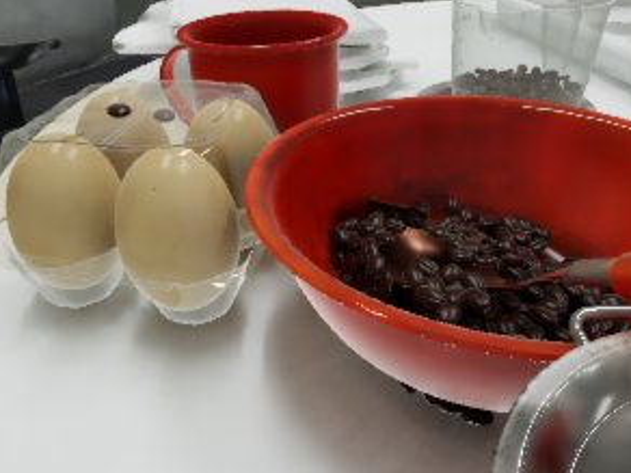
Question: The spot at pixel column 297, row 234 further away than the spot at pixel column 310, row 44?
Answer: no

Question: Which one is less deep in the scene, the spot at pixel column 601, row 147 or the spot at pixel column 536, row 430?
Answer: the spot at pixel column 536, row 430

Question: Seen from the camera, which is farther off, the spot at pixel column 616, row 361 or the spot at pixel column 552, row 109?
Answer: the spot at pixel column 552, row 109

